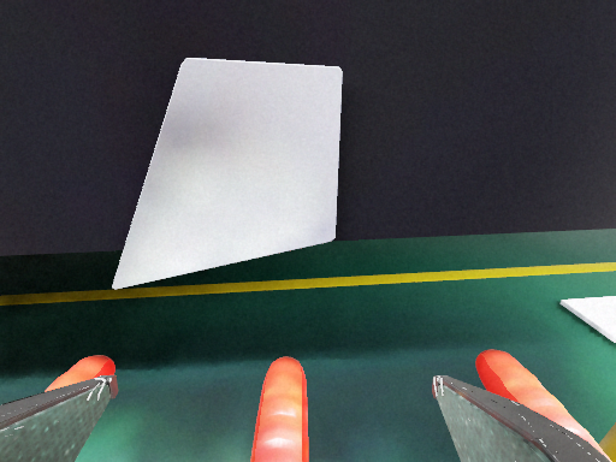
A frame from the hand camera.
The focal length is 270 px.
what depth is the spot at pixel <582, 248> at
Use centimeters. Reply in plain English.
The range from the camera to the spot at pixel <582, 248> is 78 cm.
farther from camera: the spot at pixel <262, 283> or the spot at pixel <368, 412>? Reply in plain English.
Comparing the spot at pixel <368, 412> and the spot at pixel <262, 283>, the more distant object is the spot at pixel <262, 283>.
Please report the distance between the lens and the spot at pixel <540, 10>. Use centimeters. Reply in plain English.
The spot at pixel <540, 10> sits 10 cm from the camera.
Could you estimate how far the spot at pixel <450, 187> is from the camera? Use centimeters. Reply in plain English.
The spot at pixel <450, 187> lies at roughly 13 cm from the camera.
What distance separates the spot at pixel <282, 178> from the camera? Use centimeters. Reply in plain English.
The z-distance from the camera to the spot at pixel <282, 178> is 11 cm.
The spot at pixel <282, 178> is how far from the spot at pixel <540, 10>? Use centimeters. Reply in plain English.
The actual distance between the spot at pixel <540, 10> and the spot at pixel <282, 178> is close to 11 cm.
